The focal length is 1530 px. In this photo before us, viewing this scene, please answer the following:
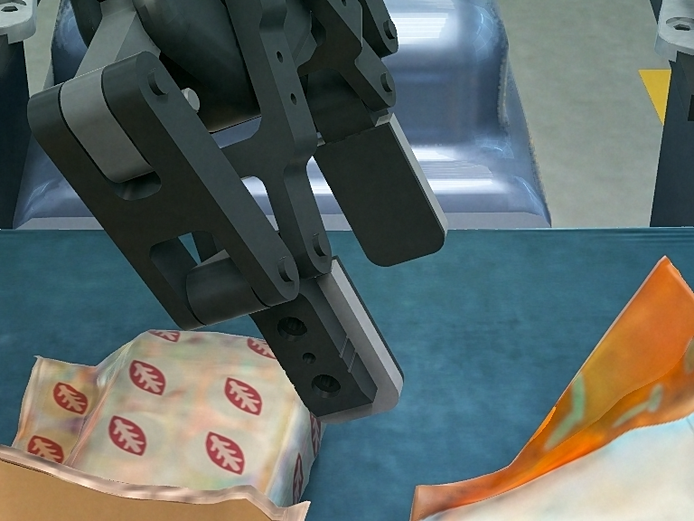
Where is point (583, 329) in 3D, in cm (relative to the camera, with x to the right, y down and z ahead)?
(8.8, 2.6, 57.1)

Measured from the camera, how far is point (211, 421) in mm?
472

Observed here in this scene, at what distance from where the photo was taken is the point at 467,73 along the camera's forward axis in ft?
2.46

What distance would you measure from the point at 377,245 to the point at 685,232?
271mm

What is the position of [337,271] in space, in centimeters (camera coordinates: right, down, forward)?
(-0.2, 0.2, 32.3)

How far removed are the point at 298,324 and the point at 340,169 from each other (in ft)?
0.22

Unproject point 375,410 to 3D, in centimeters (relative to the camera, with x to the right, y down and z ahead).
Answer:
(0.6, 3.3, 33.8)

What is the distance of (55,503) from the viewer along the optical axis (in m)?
0.27

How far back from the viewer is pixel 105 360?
0.52 metres

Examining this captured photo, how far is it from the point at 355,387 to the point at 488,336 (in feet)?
0.81

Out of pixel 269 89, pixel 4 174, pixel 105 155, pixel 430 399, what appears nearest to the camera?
pixel 105 155

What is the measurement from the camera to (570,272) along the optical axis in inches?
23.75

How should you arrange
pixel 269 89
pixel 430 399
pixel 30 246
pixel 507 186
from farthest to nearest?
pixel 507 186, pixel 30 246, pixel 430 399, pixel 269 89

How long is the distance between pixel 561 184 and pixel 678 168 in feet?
4.36

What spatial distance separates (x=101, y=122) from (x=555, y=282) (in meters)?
0.35

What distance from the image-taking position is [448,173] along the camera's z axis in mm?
759

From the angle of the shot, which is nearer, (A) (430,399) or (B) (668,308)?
(B) (668,308)

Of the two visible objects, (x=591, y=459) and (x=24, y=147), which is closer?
(x=591, y=459)

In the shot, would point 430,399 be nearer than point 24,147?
Yes

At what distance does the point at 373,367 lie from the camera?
13.06 inches

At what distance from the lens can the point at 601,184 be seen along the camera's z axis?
2139 mm

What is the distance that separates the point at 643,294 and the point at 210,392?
5.66 inches

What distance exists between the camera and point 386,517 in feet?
1.59
